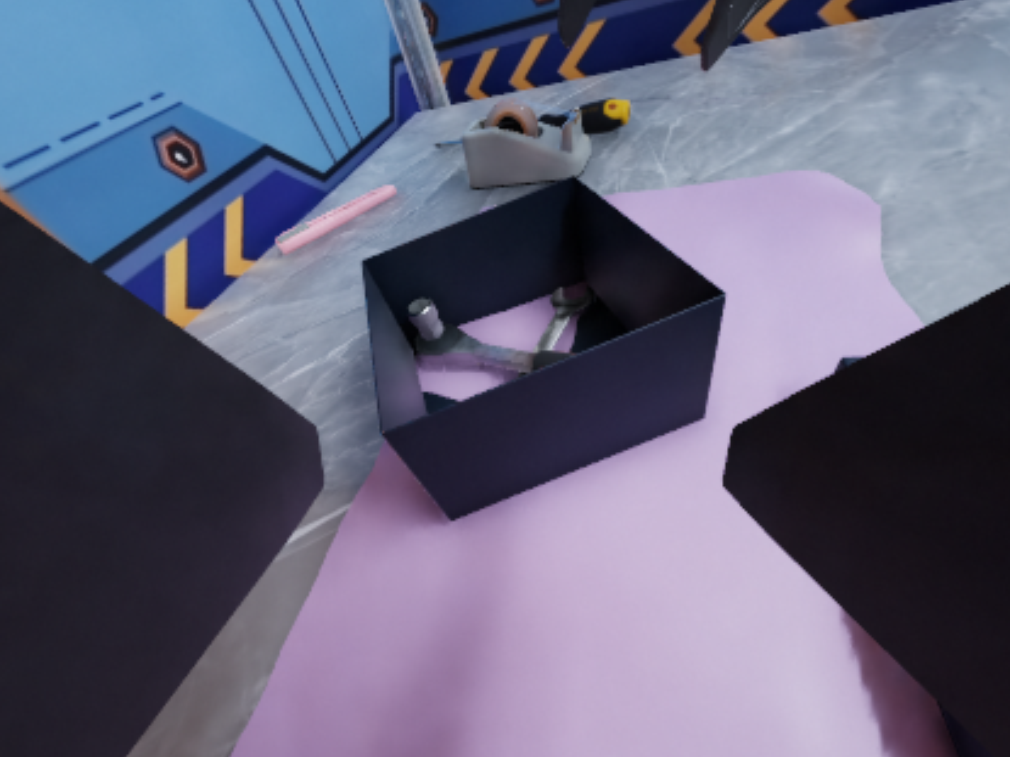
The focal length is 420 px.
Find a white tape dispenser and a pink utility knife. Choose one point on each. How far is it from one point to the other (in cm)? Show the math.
White tape dispenser: at (524, 144), depth ≈ 38.2 cm
Pink utility knife: at (322, 225), depth ≈ 44.5 cm
Gap in the image plane ≈ 21.6 cm
Depth gap = 44.5 - 38.2 = 6.3 cm
Straight-line distance = sqrt(gap in the image plane^2 + depth gap^2) = sqrt(21.6^2 + 6.3^2) = 22.5 cm
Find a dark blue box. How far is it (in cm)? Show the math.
Position in the image: (536, 439)
Opposite edges: (377, 403), (697, 272)
Apparent size = sqrt((697 - 377)^2 + (403 - 272)^2) = 346 px
True size ≈ 13.1 cm
Depth = focal length * true size / apparent size = 420 * 13.1 / 346 = 15.9 cm
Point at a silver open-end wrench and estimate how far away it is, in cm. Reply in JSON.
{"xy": [582, 305], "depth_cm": 25.3}
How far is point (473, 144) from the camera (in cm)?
39.9
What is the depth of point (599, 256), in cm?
23.6
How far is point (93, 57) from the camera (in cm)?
34.2
